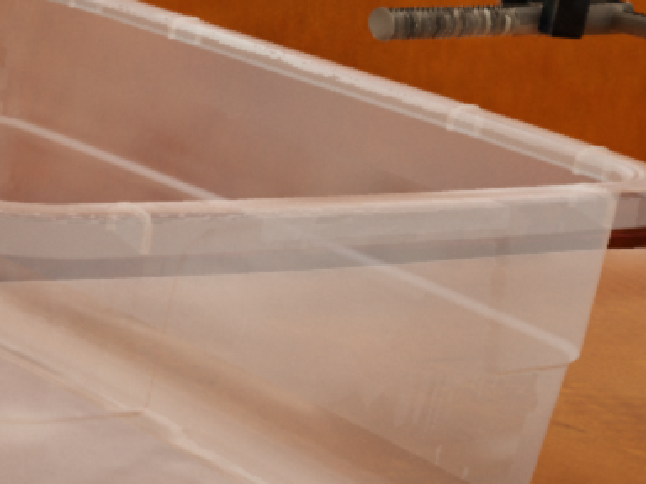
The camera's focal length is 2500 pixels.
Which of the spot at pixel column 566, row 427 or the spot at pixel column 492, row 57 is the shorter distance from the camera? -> The spot at pixel column 566, row 427
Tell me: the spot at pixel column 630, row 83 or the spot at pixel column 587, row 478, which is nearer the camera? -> The spot at pixel column 587, row 478
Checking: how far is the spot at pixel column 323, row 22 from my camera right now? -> Roughly 1.21 m
